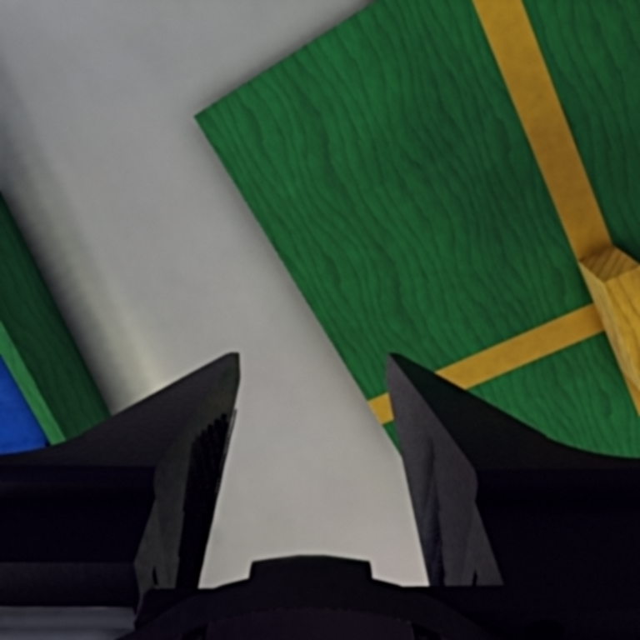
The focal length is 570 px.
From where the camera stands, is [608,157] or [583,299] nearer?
[608,157]

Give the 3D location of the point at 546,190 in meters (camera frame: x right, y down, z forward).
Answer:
(0.086, -0.049, 0.215)

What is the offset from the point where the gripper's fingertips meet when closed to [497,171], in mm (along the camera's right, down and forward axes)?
(68, -70, 42)

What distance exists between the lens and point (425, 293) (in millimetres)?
236

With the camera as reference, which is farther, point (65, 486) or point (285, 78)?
point (285, 78)

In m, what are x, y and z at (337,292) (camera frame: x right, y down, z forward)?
(0.008, -0.011, 0.238)

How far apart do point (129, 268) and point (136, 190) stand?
3.7cm

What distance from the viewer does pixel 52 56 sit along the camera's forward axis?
225 millimetres

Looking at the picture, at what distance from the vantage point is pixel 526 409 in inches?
10.08

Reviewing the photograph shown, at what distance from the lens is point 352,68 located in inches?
7.95

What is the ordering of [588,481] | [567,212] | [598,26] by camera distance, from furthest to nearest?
[567,212] > [598,26] > [588,481]

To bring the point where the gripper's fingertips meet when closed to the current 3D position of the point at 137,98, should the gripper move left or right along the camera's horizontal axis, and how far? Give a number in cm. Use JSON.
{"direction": "left", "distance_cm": 7.3}

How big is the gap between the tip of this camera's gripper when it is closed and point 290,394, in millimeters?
116

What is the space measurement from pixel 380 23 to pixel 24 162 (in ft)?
0.524

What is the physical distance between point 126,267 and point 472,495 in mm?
208

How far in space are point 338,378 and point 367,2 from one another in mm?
163

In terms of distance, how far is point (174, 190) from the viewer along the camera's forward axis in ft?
0.803

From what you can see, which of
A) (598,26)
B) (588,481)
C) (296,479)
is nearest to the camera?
(588,481)

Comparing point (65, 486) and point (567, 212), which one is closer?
point (65, 486)

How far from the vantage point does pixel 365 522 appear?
316mm

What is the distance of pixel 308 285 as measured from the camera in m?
0.237

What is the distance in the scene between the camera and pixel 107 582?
0.282 ft

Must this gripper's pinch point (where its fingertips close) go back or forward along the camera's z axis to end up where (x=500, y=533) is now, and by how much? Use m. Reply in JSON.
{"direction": "back", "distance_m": 0.083}

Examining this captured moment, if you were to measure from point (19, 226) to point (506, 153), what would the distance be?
211mm

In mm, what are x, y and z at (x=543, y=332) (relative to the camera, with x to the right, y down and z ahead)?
(95, 5, 240)

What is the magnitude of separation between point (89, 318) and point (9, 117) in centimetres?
9.4

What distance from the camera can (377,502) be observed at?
310 millimetres
